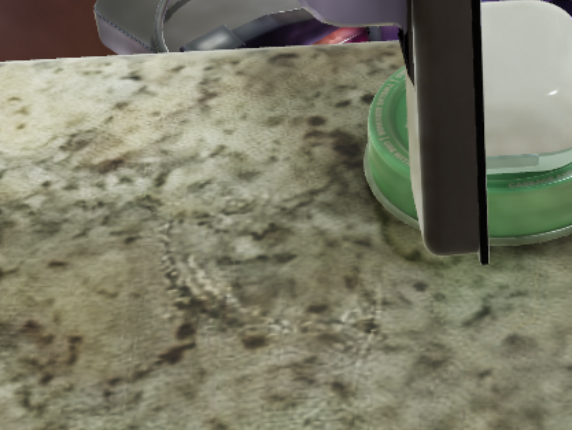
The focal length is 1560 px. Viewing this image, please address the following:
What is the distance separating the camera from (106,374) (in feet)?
1.216

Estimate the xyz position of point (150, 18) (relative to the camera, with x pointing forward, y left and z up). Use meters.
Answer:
(0.926, 0.080, 0.116)

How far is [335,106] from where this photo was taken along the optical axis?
446mm

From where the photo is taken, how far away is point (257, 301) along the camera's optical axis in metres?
0.385

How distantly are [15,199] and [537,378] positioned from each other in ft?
0.510

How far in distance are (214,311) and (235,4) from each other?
0.565 metres

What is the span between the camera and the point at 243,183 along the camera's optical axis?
42.3 centimetres

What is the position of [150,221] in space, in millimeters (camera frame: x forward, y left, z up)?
(414, 36, -2)

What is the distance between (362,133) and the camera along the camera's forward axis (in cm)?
43.5

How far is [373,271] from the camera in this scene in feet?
1.278

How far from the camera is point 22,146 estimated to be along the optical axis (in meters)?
0.447

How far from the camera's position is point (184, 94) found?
1.505ft

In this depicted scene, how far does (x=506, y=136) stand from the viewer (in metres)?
0.375

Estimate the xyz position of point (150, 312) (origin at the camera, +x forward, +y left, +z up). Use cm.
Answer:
(38.6, 3.4, -2.4)
